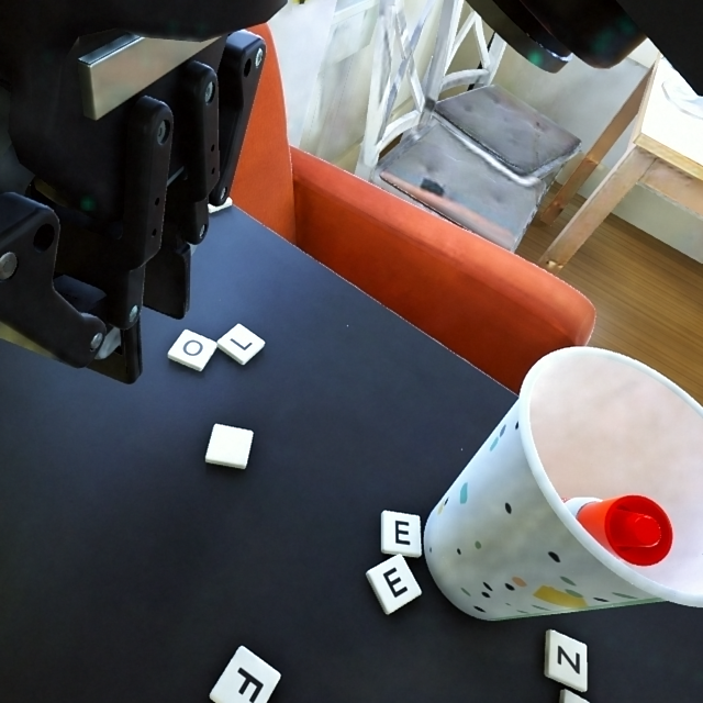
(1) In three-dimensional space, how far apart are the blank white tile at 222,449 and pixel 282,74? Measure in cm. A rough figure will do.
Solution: 99
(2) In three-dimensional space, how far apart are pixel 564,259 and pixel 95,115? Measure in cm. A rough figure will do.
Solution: 147
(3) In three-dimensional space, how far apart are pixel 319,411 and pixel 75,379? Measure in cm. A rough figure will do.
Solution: 12
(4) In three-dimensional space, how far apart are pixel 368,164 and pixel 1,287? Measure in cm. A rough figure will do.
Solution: 121
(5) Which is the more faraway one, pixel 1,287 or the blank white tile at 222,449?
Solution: blank white tile at 222,449
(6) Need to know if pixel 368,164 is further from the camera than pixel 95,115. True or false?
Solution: true
